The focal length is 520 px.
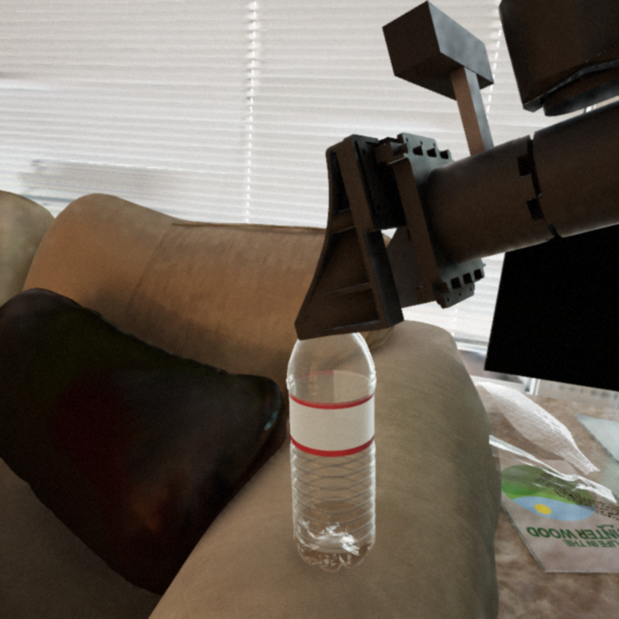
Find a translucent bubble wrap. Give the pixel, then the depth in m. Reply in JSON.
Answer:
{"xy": [517, 407], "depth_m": 0.905}

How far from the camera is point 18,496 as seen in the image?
82.5 cm

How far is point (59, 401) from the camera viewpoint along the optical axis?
0.616 m

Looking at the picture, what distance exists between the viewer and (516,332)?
862 millimetres

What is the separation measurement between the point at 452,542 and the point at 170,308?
0.584 meters

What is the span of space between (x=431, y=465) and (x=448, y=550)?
0.368ft

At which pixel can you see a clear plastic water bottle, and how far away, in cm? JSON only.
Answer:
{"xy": [322, 521], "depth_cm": 37.6}

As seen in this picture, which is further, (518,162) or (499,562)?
(499,562)

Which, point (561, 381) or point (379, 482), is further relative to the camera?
point (561, 381)

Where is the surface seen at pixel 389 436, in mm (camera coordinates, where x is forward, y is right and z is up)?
(577, 88, -140)

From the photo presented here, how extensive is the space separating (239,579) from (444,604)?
15.5 centimetres

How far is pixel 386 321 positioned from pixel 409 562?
245 millimetres

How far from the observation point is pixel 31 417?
64.2 centimetres

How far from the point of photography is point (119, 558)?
54.0 centimetres

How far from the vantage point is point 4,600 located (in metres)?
0.633

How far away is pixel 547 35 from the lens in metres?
0.239

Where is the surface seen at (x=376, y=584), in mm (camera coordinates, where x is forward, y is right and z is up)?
(388, 50, -204)

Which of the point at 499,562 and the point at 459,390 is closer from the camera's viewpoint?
the point at 499,562

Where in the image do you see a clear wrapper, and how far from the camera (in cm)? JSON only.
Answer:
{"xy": [583, 492], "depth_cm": 66.5}

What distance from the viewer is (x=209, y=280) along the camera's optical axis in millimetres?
868
